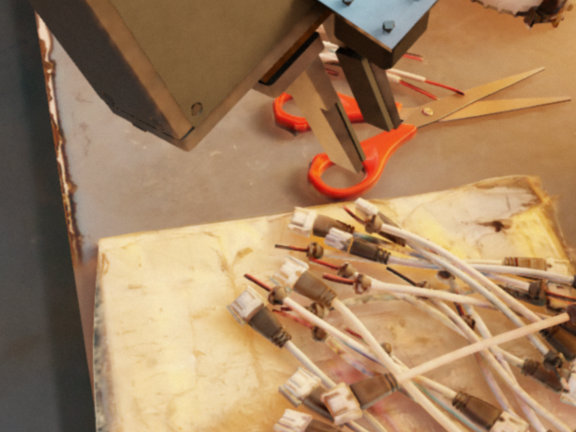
**Question:** what is distance between the red handled scissors at pixel (449, 112) and the white wire at pixel (303, 430)
**Answer:** Approx. 23.1 cm.

**Question:** What depth would a depth sensor at the camera report for the white wire at pixel (303, 430)?
**Answer:** Approx. 37.4 cm.

**Question:** The spot at (239, 419) is how far from the camera?
**Answer:** Approx. 39.1 cm.

**Question:** Give me the direct distance from the spot at (401, 268) to the spot at (528, 335).
**Answer:** Approx. 7.3 cm.

